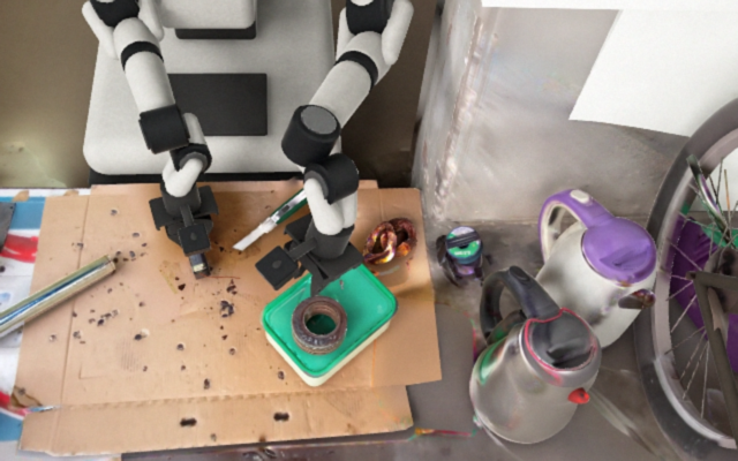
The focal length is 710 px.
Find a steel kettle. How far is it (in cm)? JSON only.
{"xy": [557, 368], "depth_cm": 94.1}
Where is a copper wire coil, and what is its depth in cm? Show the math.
Location: (391, 251)
Edge pixels: (365, 243), (396, 243)
Apparent size = 396 − 365 = 31 px
Real size ≈ 5.6 cm
Distance from the camera = focal length × real size ÷ apparent size = 710 × 5.6 ÷ 31 = 128.3 cm
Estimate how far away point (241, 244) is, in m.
1.246
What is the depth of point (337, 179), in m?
0.882
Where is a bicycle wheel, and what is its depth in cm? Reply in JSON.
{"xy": [650, 342], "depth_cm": 117.8}
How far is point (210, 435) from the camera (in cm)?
108.1
